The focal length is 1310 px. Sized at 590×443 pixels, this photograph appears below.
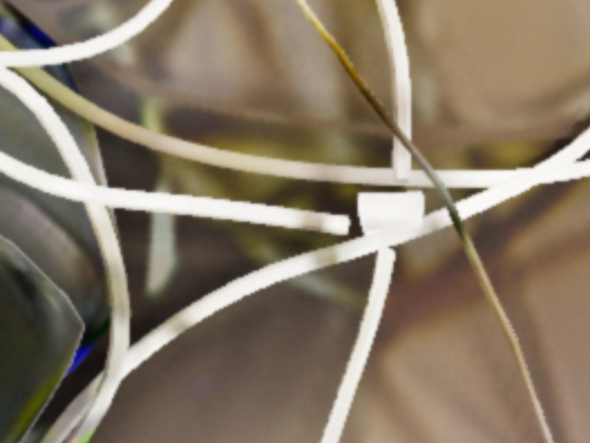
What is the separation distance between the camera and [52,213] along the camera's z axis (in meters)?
0.32

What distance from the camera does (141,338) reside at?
0.30 meters

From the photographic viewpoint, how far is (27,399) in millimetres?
290

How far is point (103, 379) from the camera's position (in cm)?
29.1

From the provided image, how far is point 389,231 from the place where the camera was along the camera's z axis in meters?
0.32

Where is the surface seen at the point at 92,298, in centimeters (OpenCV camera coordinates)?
(-4.9, 1.9, 31.3)

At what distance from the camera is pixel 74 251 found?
1.034 ft

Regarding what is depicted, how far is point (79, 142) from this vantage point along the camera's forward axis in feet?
1.05

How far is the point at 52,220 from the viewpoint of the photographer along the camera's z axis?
316 millimetres

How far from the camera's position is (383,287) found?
0.30 meters
